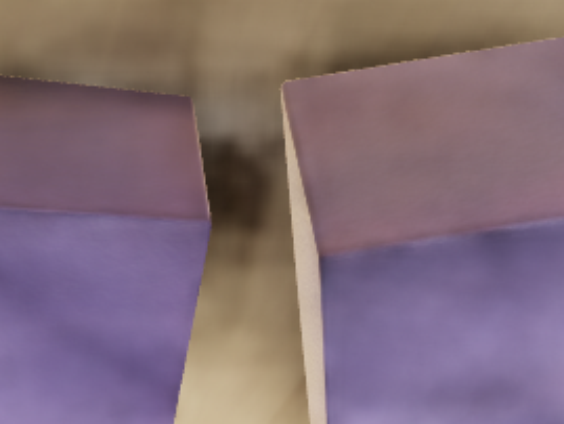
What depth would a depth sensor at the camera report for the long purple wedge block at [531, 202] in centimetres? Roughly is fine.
I'd estimate 8 centimeters.
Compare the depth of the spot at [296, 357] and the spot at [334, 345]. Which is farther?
I'd go with the spot at [296, 357].
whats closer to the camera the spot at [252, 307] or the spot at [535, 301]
Going with the spot at [535, 301].
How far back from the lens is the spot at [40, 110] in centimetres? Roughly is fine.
It's about 11 centimeters away.
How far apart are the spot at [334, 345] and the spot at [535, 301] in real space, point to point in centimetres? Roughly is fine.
Around 3 centimeters, point to point.
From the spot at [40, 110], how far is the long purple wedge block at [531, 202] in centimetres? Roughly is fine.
Just about 8 centimeters.
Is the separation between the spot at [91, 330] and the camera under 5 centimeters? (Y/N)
N
